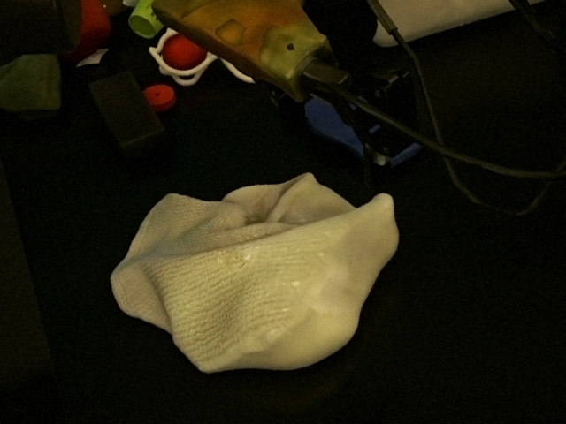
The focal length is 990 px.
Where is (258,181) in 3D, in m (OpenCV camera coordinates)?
(-0.024, -0.030, 0.962)

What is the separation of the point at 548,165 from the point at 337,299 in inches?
11.06

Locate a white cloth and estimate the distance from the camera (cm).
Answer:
(218, 273), 79.3 cm

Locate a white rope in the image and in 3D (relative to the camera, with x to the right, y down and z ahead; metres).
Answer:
(201, 70), at (-0.089, -0.154, 1.076)

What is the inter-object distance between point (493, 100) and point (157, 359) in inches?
17.44

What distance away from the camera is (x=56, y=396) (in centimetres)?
171.8

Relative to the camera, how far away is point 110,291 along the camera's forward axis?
87.7 centimetres

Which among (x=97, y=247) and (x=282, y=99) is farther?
(x=97, y=247)

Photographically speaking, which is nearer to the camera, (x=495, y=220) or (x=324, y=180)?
(x=495, y=220)

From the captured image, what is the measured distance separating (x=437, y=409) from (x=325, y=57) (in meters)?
0.31

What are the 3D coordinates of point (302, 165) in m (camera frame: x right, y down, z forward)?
(0.019, -0.045, 0.973)

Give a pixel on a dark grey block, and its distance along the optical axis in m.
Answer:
[122,123], 1.010 m

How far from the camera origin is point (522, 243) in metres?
0.87

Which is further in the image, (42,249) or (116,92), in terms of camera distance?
(116,92)

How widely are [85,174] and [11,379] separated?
0.87 metres

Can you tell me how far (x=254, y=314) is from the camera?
2.512 ft

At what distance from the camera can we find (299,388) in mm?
780

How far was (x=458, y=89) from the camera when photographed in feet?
3.39

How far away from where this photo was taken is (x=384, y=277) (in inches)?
33.65

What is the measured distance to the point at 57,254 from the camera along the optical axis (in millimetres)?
918
